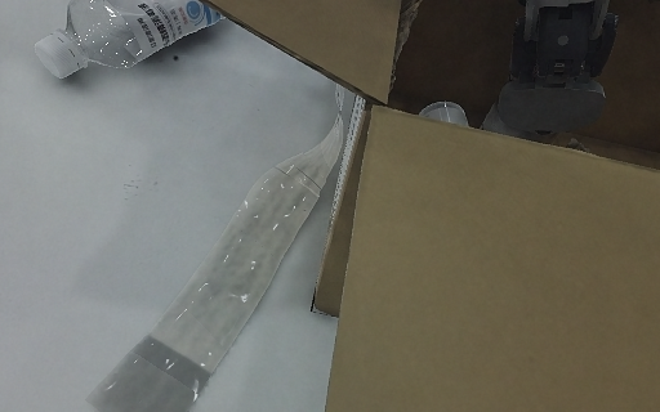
[request] How much deeper does the clear tape strip located at 188,328 sit in the image than point 382,66 (centimeters)? Round it.
[reply] 9
[request] What distance separates point 534,249 from the camera (centimeters)? Round it.
[reply] 13
[request] Distance of point 156,1 from the lens (centimeters)? Round it.
[reply] 39
[request] From where this photo was taken, how far away is point 177,198 (centimeters)? Round it.
[reply] 33
[request] Looking at this photo, what's the depth of point 117,291 (centimeters)? Round it.
[reply] 28
[request] Please compute the straight-line distance between point 235,186 and the clear tape strip located at 188,328. Report lengths in centimeters. Round it.
[reply] 11
[request] Camera distance of point 99,224 (centimeters)? Round it.
[reply] 31
